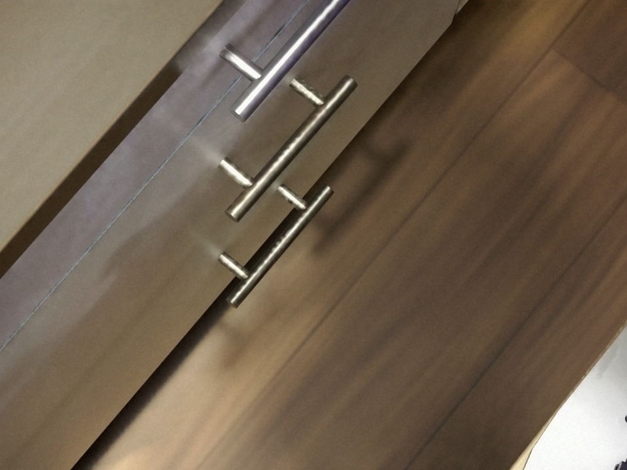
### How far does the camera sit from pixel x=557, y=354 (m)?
1.94

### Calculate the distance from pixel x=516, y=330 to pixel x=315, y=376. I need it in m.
0.20

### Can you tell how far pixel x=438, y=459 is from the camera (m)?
1.91

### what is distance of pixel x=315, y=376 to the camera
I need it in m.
1.92

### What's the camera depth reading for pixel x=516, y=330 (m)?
1.94

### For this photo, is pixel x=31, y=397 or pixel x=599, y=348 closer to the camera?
pixel x=31, y=397

